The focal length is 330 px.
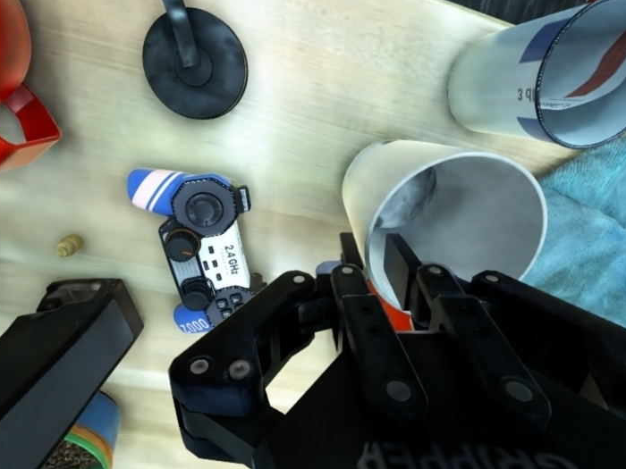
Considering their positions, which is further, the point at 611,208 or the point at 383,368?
the point at 611,208

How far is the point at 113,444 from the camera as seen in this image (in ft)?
1.069

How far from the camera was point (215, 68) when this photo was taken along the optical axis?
0.723 ft

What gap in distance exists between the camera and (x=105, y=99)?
0.774 ft

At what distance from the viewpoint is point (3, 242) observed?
0.887ft

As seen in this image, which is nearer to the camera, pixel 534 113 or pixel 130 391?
pixel 534 113

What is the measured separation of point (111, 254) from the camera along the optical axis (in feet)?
0.934

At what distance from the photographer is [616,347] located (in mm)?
87

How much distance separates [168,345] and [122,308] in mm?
70

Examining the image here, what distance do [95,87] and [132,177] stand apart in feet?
0.229

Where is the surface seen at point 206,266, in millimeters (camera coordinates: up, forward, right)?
(-25, 255, -85)

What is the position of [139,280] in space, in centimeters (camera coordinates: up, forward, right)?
(-4.2, 29.8, -16.3)

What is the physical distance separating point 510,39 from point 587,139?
7.4 centimetres

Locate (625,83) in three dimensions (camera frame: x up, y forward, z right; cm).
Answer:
(8.7, 19.4, 17.9)

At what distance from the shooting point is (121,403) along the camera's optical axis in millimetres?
356

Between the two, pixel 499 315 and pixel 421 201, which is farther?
pixel 421 201

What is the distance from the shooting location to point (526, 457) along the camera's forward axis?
63 mm

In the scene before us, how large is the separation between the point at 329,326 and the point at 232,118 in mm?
192

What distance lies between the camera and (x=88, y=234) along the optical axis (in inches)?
10.84

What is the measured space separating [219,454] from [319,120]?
230 millimetres

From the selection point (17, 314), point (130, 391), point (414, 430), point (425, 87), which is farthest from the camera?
point (130, 391)

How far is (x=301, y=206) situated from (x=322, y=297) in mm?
175

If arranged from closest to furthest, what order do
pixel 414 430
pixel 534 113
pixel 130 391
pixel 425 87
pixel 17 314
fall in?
pixel 414 430 → pixel 534 113 → pixel 425 87 → pixel 17 314 → pixel 130 391
